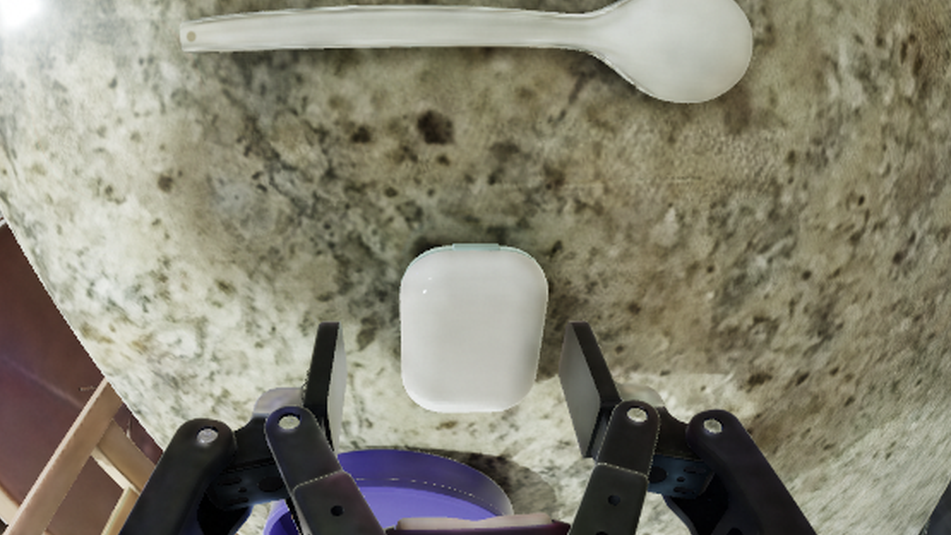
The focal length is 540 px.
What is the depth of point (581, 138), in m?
0.15
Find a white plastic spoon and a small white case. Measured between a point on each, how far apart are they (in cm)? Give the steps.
White plastic spoon: pixel (698, 19), depth ≈ 12.5 cm
Small white case: pixel (449, 292), depth ≈ 15.1 cm
Gap in the image plane ≈ 9.9 cm
Depth gap = 15.1 − 12.5 = 2.6 cm
Total distance = √(gap in the image plane² + depth gap²) = √(9.9² + 2.6²) = 10.2 cm
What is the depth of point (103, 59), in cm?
14.5
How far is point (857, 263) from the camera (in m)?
0.17
